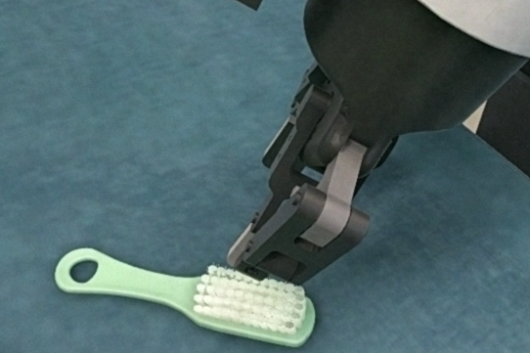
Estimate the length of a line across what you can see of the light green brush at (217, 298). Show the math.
Actual size ≈ 16.6 cm
Edges: (59, 262), (314, 320)
Size in pixels = sqrt((314 - 59)^2 + (320 - 262)^2) = 262 px
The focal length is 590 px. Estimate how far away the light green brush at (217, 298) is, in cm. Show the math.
Distance from the camera = focal length * actual size / size in pixels = 590 * 16.6 / 262 = 37.4 cm
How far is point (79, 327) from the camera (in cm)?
34.7
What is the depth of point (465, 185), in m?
0.44
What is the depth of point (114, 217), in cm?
40.7
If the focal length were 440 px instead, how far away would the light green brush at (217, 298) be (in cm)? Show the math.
Distance from the camera = focal length * actual size / size in pixels = 440 * 16.6 / 262 = 27.9 cm
